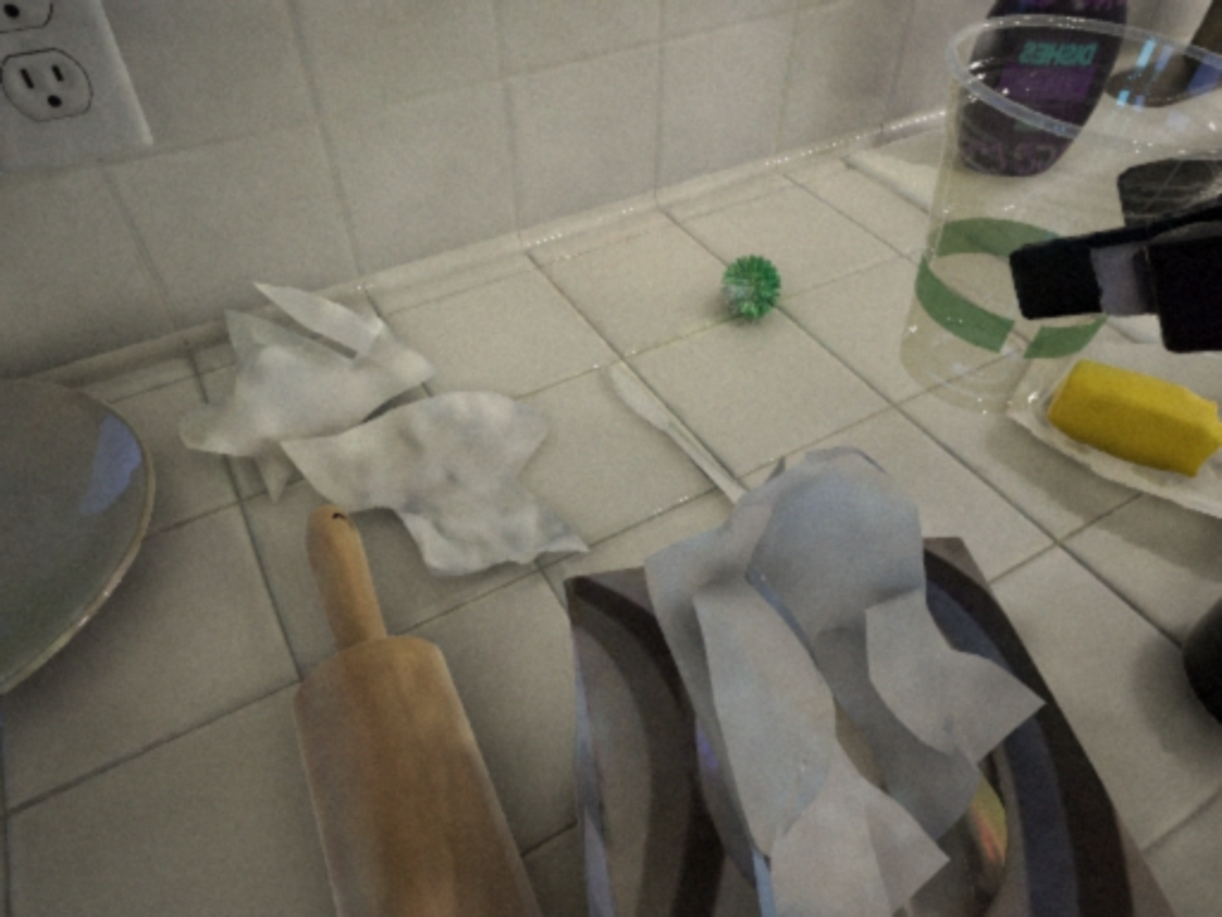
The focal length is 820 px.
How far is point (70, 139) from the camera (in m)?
0.39
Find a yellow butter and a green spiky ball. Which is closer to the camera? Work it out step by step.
Yellow butter: pixel (1192, 426), depth ≈ 40.2 cm
Green spiky ball: pixel (753, 278), depth ≈ 49.2 cm
Comparison: 40.2 < 49.2
Closer to the camera: yellow butter
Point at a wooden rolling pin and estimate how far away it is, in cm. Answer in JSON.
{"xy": [371, 741], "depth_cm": 26.5}
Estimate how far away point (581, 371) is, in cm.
47.9
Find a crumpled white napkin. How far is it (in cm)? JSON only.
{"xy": [428, 483], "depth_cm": 40.6}
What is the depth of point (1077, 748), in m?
0.19
